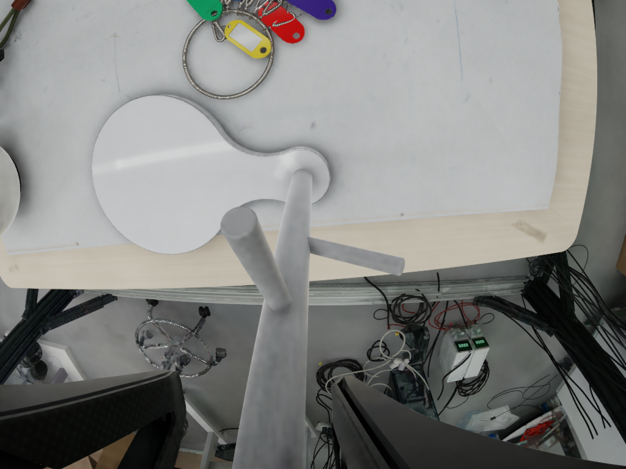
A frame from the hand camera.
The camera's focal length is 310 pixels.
The spot at pixel (x=444, y=245) and the key ring seen at (x=278, y=18) are 30 centimetres apart.
Seen from the camera, the white peg stand seen at (x=183, y=167) lies further off than the key ring seen at (x=278, y=18) by about 5 centimetres.
Depth comparison of the spot at pixel (x=230, y=345) and the spot at pixel (x=150, y=73): the farther is the spot at pixel (x=230, y=345).
